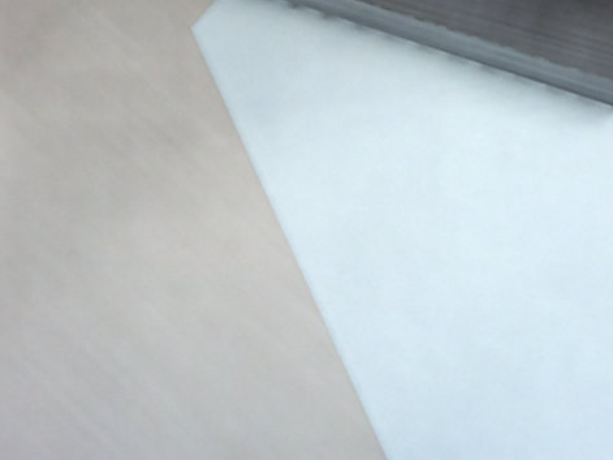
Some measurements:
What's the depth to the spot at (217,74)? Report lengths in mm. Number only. 189
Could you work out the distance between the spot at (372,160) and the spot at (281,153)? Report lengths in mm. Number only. 15
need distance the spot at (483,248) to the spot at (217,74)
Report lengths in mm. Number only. 54
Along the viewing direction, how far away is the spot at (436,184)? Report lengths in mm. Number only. 184
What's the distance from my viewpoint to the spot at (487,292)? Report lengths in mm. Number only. 179
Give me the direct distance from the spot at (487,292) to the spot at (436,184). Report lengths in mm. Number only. 20
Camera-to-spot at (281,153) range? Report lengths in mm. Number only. 185
